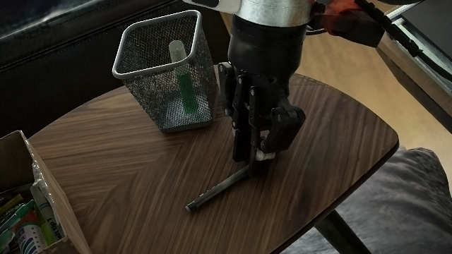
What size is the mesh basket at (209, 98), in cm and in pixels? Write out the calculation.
True span: about 13.5 cm
Edge pixels: (151, 19), (178, 131)
Apparent span = sqrt((178 - 151)^2 + (131 - 19)^2) = 115 px
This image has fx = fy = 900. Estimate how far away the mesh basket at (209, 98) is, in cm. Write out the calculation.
Distance from the camera = focal length * true span / apparent span = 900 * 13.5 / 115 = 105.7 cm
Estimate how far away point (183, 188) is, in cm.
99.4
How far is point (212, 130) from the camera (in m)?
1.05
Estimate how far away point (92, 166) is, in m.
1.07
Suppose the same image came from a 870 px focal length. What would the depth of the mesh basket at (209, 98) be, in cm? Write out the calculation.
Distance from the camera = focal length * true span / apparent span = 870 * 13.5 / 115 = 102.1 cm
